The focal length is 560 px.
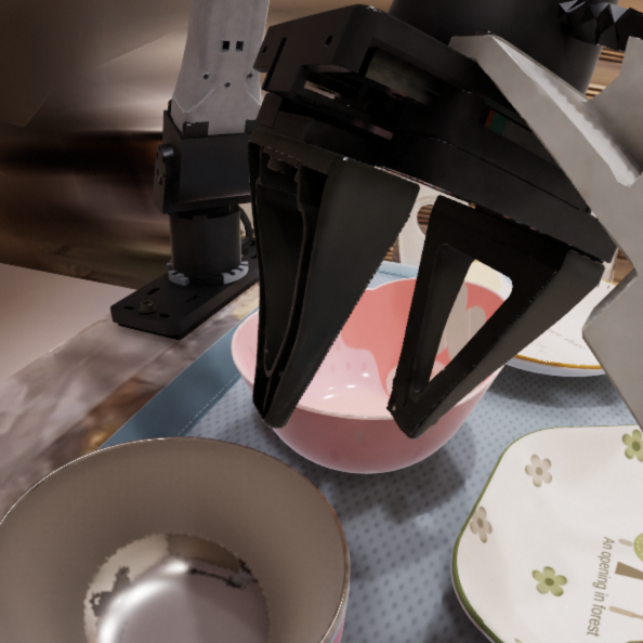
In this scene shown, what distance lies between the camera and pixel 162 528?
8.41 inches

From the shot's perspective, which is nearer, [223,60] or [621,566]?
[621,566]

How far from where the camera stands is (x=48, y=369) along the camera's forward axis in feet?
1.234

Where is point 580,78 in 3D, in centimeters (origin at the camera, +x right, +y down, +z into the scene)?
(6.1, -5.9, 11.6)

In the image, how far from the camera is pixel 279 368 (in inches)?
5.63

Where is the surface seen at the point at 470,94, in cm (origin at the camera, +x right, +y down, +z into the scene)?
(2.9, -4.5, 10.2)

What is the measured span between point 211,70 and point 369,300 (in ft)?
0.636

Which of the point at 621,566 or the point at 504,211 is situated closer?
the point at 504,211

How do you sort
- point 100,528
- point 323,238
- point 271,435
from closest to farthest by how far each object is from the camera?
point 323,238 < point 100,528 < point 271,435

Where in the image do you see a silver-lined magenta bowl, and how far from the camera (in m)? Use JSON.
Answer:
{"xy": [247, 558], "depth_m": 0.209}

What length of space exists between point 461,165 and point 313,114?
48 mm

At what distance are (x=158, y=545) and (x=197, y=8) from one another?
33.3 centimetres

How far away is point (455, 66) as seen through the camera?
9.9cm

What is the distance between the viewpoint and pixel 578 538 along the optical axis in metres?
0.230

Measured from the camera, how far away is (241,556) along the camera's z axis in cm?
21.0

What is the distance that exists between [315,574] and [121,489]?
0.083 metres

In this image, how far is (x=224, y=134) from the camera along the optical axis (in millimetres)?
396

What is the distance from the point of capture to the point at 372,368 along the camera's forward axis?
1.130 feet
